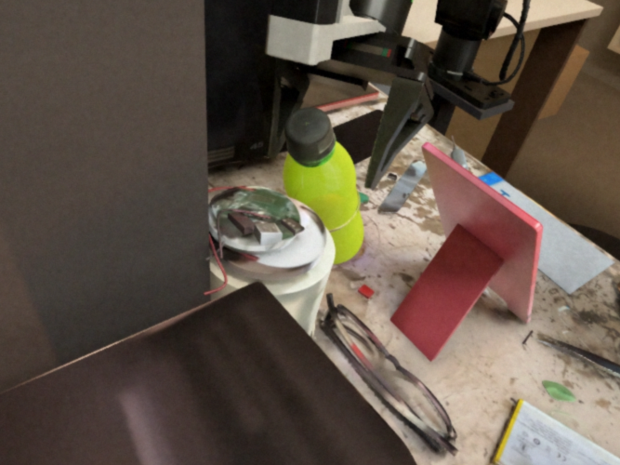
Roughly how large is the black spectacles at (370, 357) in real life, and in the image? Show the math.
True size ≈ 14.0 cm
Edges: (325, 312), (455, 442)
Size in pixels = √((455 − 325)² + (442 − 312)²) = 184 px
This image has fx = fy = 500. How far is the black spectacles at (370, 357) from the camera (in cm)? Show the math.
Depth = focal length × true size / size in pixels = 500 × 14.0 / 184 = 38.0 cm
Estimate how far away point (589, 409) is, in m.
0.40
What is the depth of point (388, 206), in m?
0.54
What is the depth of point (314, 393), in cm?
23.6
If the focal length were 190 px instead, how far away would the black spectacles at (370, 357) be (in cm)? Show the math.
Depth = focal length × true size / size in pixels = 190 × 14.0 / 184 = 14.5 cm
